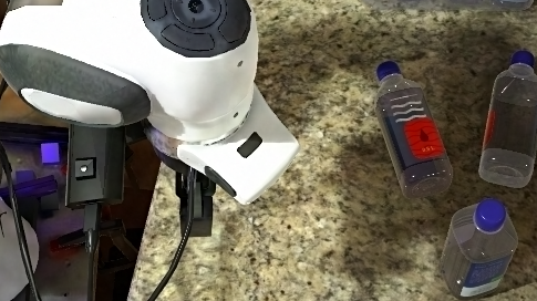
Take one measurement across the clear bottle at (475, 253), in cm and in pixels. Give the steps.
True size: about 7.0 cm
Endpoints: (445, 242), (508, 265)
Apparent size = sqrt((508 - 445)^2 + (265 - 242)^2) = 67 px
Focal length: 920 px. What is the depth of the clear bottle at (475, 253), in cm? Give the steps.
Depth = focal length * true size / apparent size = 920 * 7.0 / 67 = 96.1 cm
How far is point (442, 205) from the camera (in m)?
1.13
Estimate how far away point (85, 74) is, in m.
0.60
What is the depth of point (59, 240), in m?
1.23
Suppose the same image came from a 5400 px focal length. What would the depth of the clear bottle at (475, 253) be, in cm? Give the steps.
Depth = focal length * true size / apparent size = 5400 * 7.0 / 67 = 564.2 cm
